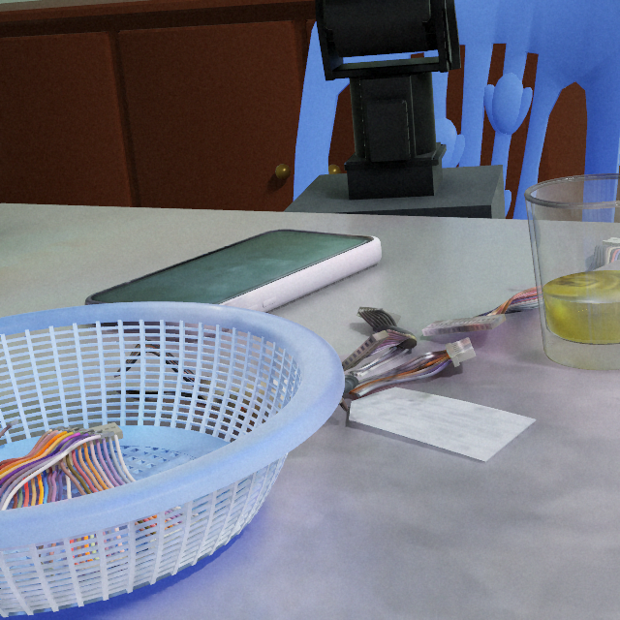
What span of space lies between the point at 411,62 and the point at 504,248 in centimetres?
21.4

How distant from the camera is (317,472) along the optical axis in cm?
41.7

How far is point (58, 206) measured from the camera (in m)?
0.923

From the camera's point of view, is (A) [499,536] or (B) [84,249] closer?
(A) [499,536]

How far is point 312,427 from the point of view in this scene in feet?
1.122

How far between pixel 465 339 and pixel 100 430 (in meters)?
0.154

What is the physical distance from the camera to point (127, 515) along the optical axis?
0.299 meters

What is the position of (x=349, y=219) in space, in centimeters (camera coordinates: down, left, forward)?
(-5.7, -2.5, 78.8)

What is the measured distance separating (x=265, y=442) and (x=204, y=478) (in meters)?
0.023

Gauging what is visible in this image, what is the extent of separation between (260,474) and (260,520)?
0.131 ft

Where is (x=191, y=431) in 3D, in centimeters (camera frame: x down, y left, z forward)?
(4.4, 4.3, 44.6)

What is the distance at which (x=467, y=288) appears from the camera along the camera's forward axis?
613 mm

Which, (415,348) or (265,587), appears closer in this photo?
(265,587)

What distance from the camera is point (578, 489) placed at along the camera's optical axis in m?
0.386

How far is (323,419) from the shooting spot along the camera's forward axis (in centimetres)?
34.8

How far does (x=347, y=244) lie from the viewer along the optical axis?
0.671 m
